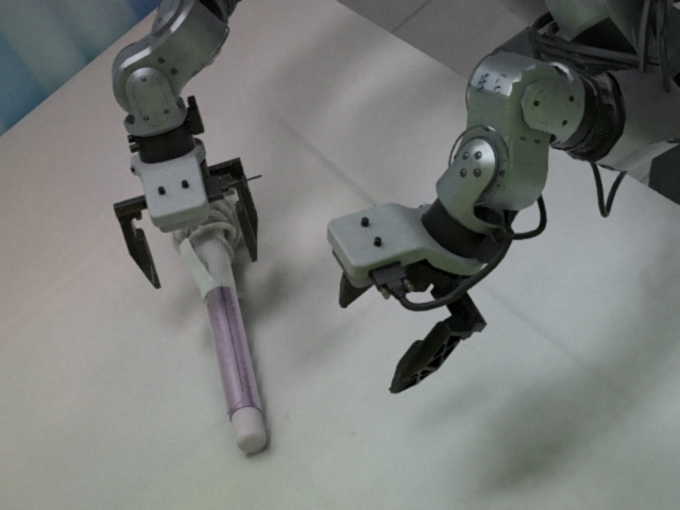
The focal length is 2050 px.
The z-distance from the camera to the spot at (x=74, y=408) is 1.83 metres.
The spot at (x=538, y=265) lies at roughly 1.72 metres from the camera.
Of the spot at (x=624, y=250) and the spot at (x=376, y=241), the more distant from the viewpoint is the spot at (x=624, y=250).
